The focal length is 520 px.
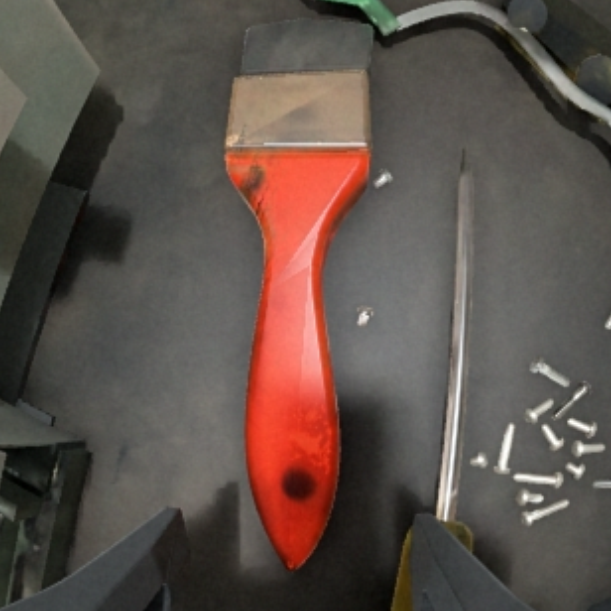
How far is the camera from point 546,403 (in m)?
0.146

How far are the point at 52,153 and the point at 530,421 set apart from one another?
0.543ft

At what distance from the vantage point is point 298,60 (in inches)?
6.42

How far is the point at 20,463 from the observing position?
0.140 metres

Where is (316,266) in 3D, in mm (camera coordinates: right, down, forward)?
(3, -11, 148)

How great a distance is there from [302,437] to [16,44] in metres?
0.131

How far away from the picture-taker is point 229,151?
15.7 centimetres

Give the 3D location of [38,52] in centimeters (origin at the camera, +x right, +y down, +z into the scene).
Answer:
(-7.6, -6.6, 11.8)

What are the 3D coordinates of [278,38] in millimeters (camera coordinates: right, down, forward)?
(-10, -95, 168)

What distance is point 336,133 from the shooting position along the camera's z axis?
0.503 ft

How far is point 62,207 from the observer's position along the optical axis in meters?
0.171

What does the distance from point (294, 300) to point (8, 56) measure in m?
0.103

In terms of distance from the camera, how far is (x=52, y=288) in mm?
168

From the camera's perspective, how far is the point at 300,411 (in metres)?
0.144

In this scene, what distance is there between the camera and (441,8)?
0.164 meters

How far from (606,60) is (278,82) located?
11.4 centimetres
